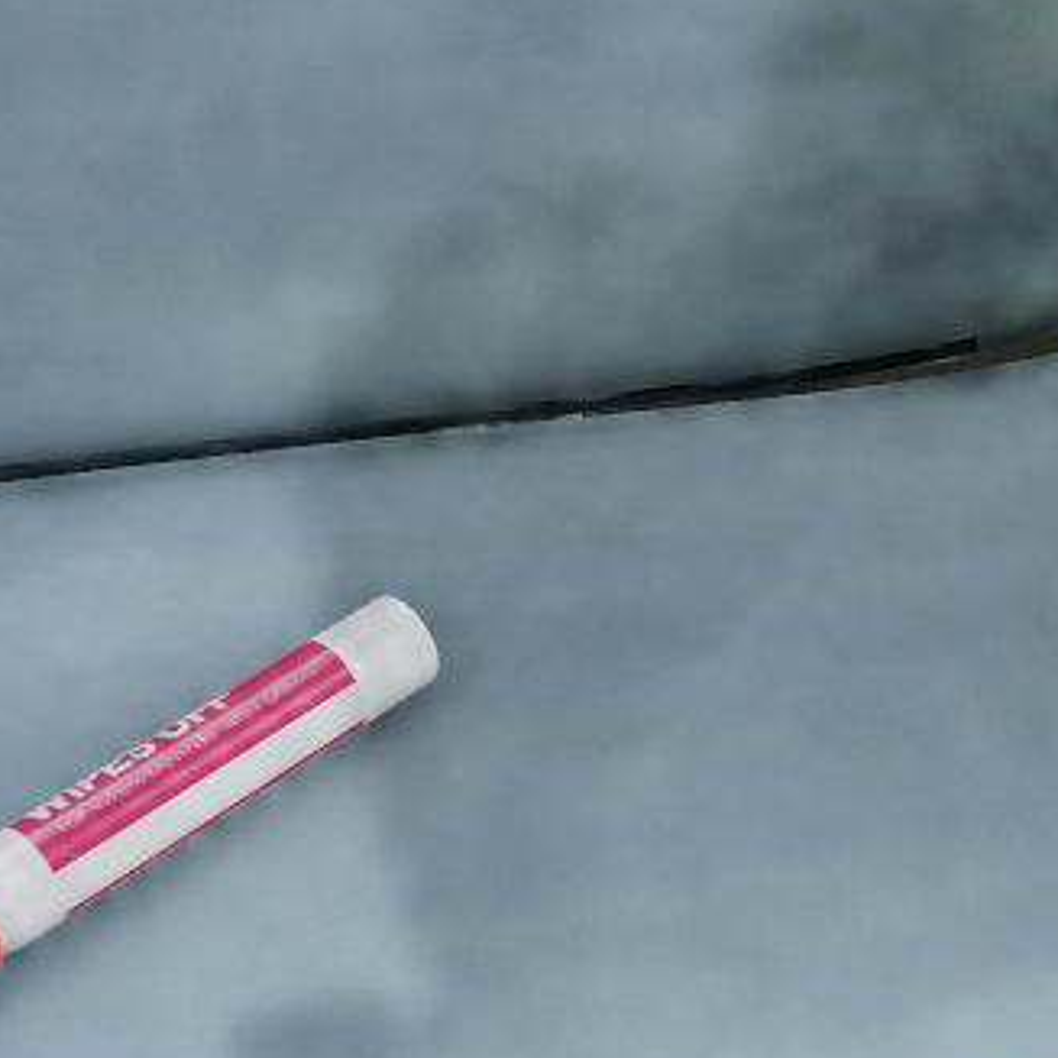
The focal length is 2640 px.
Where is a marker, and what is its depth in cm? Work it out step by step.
Location: (124, 829)
Edges: (173, 724), (227, 812)
Size in the image = sqrt((227 - 173)**2 + (812 - 724)**2) = 103 px
Actual size ~ 1.7 cm
Depth = focal length * actual size / size in the image = 2640 * 1.7 / 103 = 43.6 cm
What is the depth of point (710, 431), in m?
0.506
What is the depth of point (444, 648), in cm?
45.9
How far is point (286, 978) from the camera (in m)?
0.414
